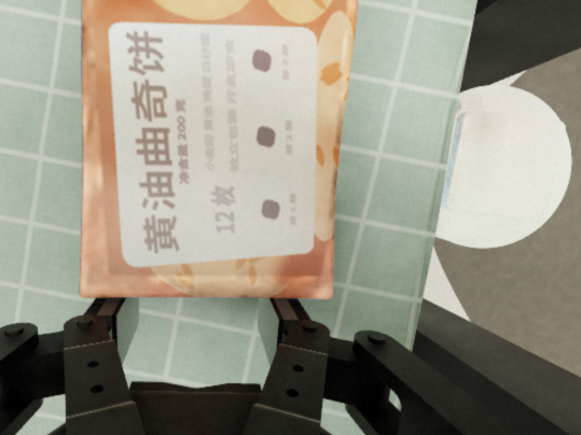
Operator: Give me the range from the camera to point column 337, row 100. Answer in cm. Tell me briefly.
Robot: Its depth is about 13.7 centimeters.
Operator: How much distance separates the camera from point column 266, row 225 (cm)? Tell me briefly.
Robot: Maybe 13.1 centimeters.
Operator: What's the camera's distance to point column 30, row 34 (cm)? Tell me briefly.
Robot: Roughly 17.2 centimeters from the viewpoint.
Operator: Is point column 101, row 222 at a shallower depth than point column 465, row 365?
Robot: Yes
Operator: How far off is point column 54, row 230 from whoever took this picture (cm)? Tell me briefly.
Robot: Roughly 18.0 centimeters from the viewpoint.
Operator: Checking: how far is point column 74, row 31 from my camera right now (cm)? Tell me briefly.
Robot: The depth is 17.7 centimeters.
